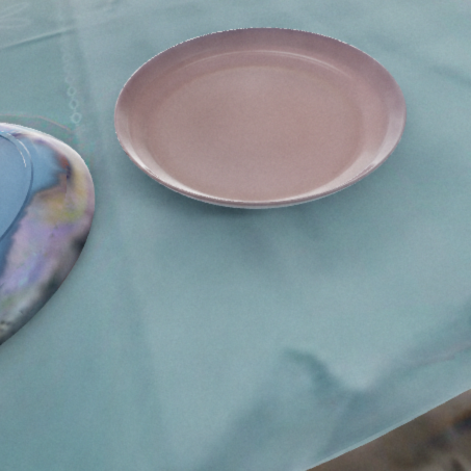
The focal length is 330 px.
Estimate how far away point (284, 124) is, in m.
0.306
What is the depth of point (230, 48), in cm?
36.9
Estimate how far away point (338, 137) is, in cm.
28.9
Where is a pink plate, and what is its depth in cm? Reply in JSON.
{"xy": [210, 118], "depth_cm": 32.1}
